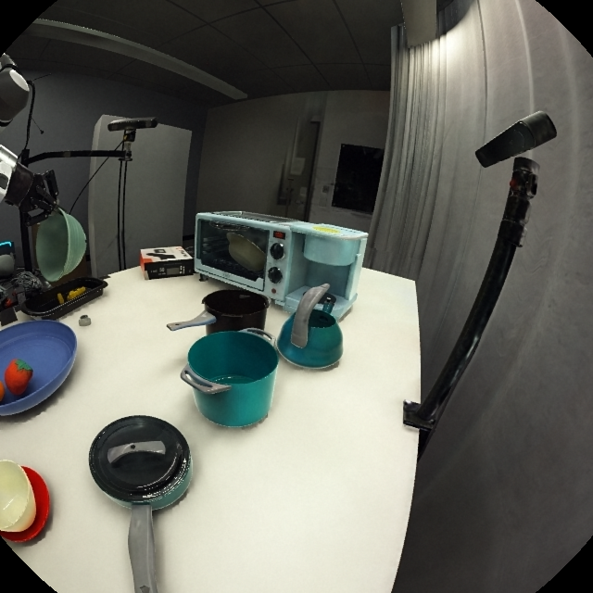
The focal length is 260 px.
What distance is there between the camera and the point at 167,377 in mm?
355

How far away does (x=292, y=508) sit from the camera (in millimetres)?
203

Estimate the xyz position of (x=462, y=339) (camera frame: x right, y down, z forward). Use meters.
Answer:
(0.209, 0.054, 0.281)

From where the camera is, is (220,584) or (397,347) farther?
(397,347)

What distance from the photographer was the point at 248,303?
50.4 centimetres

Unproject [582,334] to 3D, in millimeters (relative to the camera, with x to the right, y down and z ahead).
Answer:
(419, 55, 216)

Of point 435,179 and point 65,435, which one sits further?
point 435,179

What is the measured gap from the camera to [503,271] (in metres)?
0.236

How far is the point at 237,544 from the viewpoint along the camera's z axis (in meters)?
0.157

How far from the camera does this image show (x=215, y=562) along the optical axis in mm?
134

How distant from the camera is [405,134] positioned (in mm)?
1521

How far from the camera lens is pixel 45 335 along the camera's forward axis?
0.339 m

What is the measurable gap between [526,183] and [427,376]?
1101mm

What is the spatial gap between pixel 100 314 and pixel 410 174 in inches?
74.27

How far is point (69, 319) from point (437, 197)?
1741 millimetres

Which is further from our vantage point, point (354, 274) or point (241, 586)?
point (354, 274)

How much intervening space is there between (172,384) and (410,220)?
1725mm
